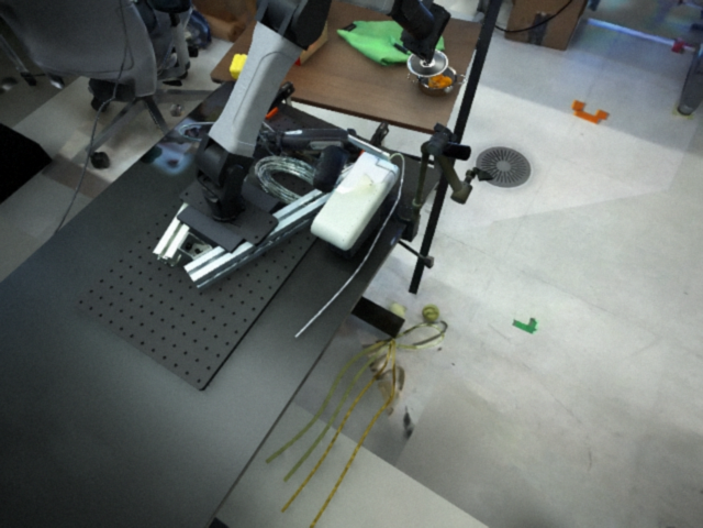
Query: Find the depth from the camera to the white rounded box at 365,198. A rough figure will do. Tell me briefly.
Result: Maybe 0.8 metres.
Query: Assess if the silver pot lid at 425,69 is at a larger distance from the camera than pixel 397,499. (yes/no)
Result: no
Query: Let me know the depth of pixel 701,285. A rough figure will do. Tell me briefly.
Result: Around 1.6 metres.
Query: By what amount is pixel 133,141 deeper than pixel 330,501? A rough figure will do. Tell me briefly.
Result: Depth difference is 0.7 metres.
